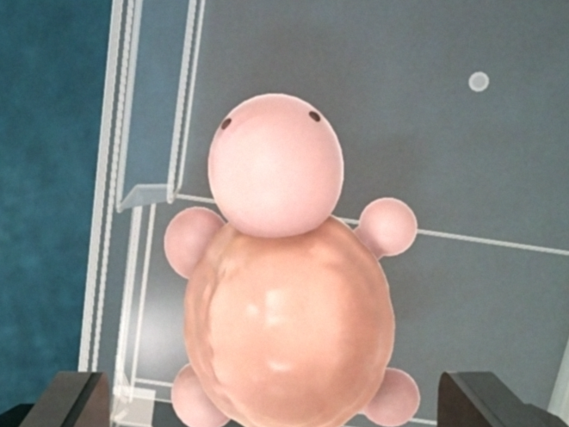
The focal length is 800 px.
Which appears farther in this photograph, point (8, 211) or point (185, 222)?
point (8, 211)

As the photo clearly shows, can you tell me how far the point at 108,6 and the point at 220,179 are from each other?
5.6 cm

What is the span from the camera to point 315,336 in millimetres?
167

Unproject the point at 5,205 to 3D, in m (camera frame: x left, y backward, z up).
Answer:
(0.072, -0.205, 0.002)

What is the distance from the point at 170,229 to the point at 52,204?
39 mm

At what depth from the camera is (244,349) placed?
0.17 metres

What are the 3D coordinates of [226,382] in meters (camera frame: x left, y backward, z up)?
(0.012, -0.173, -0.037)

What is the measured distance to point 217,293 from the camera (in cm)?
17.2

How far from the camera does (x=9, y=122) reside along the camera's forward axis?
198 mm

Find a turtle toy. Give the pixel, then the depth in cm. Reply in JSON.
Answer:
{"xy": [308, 354], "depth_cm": 16.7}

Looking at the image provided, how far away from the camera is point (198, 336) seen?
17.7cm

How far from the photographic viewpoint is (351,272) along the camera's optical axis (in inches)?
6.81

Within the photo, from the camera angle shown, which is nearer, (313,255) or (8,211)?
(313,255)

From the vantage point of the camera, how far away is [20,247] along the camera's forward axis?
208 mm

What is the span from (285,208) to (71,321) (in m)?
0.08

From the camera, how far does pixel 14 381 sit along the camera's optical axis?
220 mm

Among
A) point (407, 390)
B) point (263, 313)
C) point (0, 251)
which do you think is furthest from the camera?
point (0, 251)
